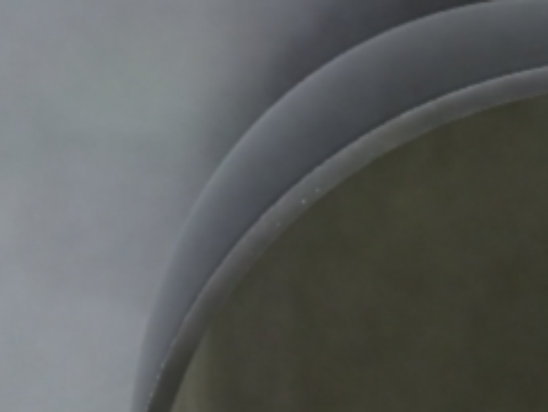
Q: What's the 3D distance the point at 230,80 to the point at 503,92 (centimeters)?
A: 9.6 centimeters
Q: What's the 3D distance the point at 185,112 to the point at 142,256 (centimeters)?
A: 2.2 centimeters
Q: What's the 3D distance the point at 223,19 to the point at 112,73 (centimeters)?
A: 1.8 centimeters
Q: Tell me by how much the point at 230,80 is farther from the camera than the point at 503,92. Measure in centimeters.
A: 9.2 centimeters
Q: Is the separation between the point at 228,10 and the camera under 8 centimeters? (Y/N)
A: N
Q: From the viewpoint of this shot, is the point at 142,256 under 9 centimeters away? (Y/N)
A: N
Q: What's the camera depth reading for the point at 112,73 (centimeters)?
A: 20.5 centimeters
